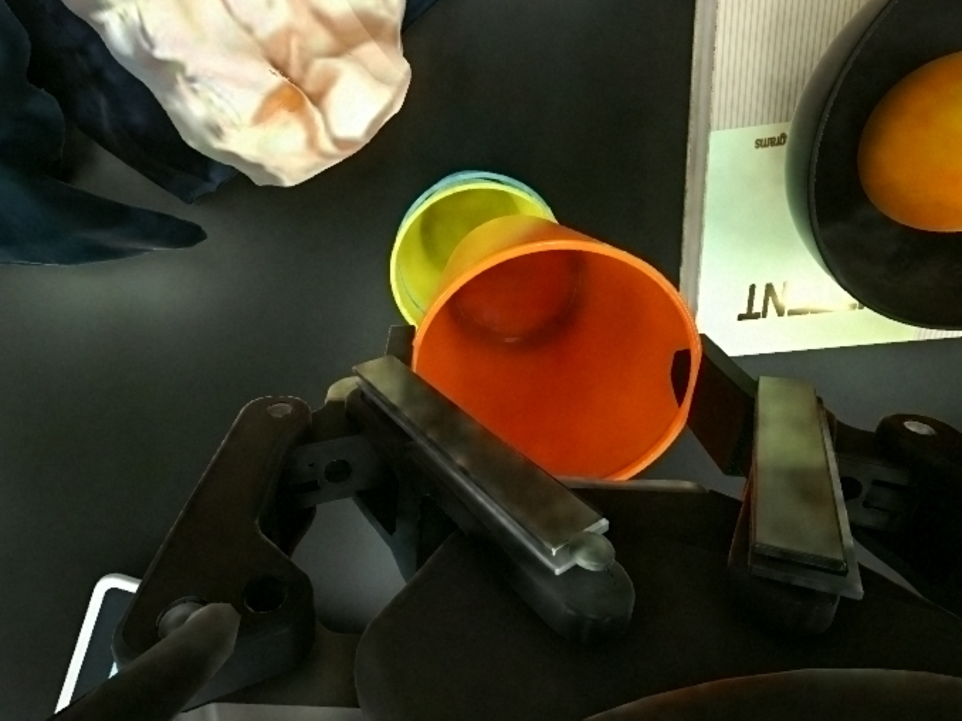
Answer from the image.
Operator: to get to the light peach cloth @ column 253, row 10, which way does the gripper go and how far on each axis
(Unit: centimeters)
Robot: 10.9 centimetres left, 10.3 centimetres up and 11.0 centimetres forward
